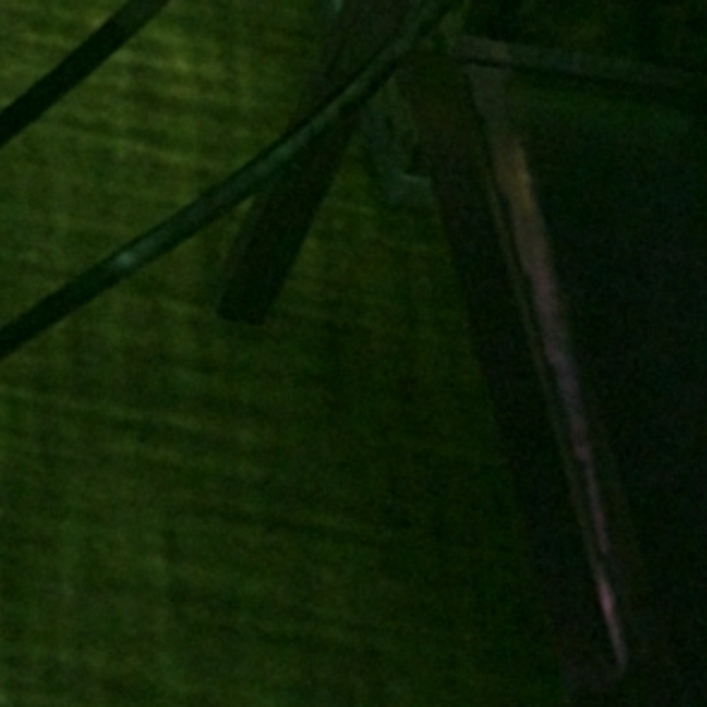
the spot at pixel column 439, row 346 vs the spot at pixel column 638, row 602 closest: the spot at pixel column 638, row 602
the spot at pixel column 293, row 689 camera depth: 1.62m
depth of the spot at pixel column 564, row 478: 1.53m
the spot at pixel column 154, row 588 depth estimate: 1.64m
camera-to-spot at pixel column 506, row 176 distance: 1.65m
